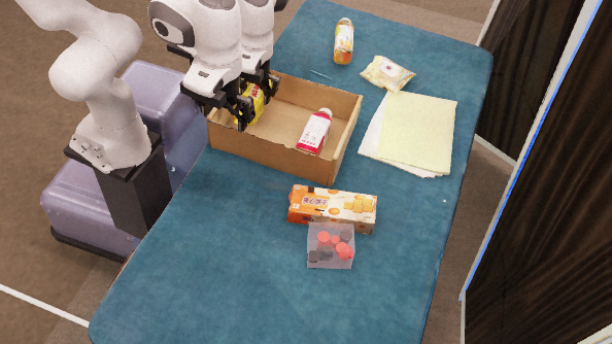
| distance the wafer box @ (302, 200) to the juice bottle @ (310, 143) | 0.18 m |
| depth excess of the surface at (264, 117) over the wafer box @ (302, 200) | 0.23 m |
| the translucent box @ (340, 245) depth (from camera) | 1.33 m |
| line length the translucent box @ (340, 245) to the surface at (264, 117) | 0.52 m |
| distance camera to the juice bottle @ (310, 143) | 1.54 m |
